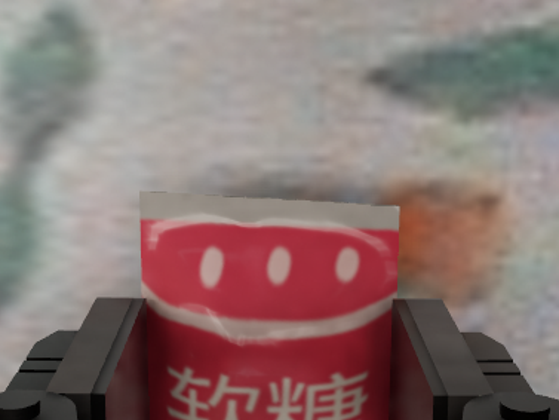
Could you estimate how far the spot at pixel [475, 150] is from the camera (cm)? 18 cm.
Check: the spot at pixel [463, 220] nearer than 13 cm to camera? No.
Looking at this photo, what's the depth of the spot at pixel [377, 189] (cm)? 18 cm.
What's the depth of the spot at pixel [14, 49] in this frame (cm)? 17 cm.
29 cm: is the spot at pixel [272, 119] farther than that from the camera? No.
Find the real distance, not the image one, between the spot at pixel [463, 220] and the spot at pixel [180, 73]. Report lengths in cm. 5 cm.
